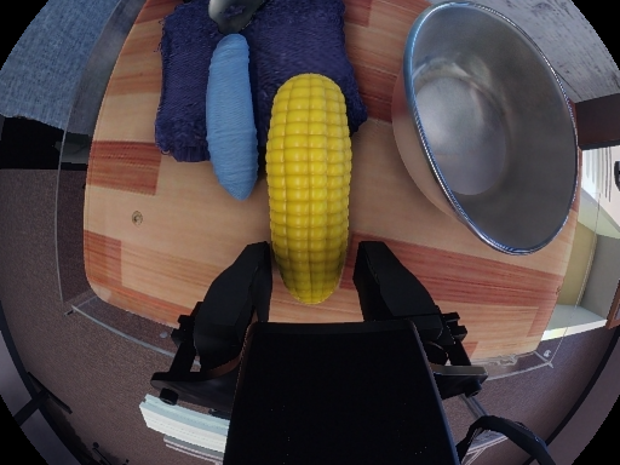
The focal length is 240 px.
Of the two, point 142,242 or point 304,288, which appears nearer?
point 304,288

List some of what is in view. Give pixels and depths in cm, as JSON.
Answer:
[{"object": "yellow corn cob", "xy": [314, 99], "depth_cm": 7.2}, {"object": "silver metal pot", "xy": [447, 107], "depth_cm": 10.6}, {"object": "spoon", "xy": [233, 99], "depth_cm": 8.6}]

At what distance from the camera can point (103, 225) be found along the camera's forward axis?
0.112 m

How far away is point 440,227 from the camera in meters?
0.118

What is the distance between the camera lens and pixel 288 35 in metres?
0.092

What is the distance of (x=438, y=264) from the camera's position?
12.1 centimetres

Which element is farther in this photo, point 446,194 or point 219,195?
point 219,195

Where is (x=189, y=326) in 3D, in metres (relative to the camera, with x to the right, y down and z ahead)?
(-0.041, 0.032, 0.071)

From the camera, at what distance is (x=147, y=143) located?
0.348 feet

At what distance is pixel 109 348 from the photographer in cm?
70.2

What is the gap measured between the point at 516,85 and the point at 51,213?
1.344 m

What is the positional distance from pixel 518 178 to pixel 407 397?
15.2 cm

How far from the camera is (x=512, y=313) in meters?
0.130

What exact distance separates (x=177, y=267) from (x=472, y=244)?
0.555ft

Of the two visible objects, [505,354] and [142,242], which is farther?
[505,354]

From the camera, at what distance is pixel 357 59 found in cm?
10.3

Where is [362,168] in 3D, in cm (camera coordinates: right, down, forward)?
(2.6, -3.1, 11.2)

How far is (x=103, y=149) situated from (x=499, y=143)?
0.246 meters
